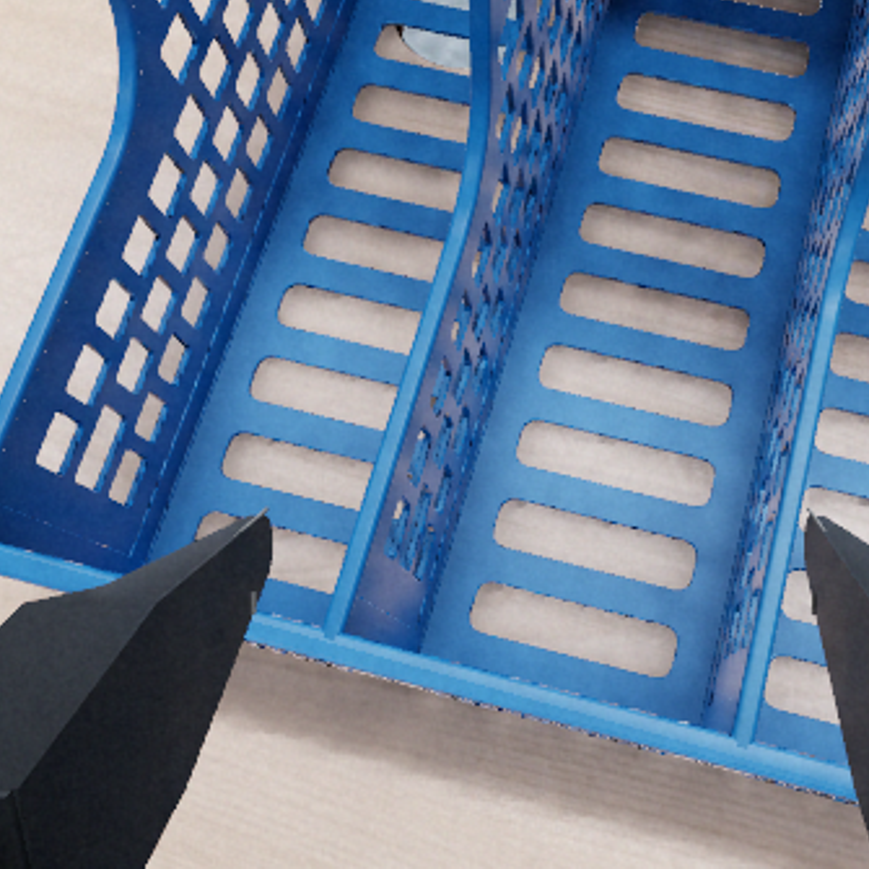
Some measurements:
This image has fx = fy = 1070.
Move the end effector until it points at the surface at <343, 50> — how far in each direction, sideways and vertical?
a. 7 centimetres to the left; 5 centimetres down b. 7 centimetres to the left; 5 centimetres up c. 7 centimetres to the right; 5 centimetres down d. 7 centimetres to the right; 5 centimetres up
b.
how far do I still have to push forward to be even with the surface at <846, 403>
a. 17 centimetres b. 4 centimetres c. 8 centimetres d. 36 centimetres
a.
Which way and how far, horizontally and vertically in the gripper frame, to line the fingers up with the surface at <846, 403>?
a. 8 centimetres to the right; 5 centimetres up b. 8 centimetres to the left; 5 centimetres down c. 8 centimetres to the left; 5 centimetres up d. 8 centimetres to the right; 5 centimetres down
d.
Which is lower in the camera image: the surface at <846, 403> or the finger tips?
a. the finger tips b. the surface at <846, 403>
a.
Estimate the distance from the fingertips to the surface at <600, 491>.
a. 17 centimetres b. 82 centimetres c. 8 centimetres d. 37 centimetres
a.
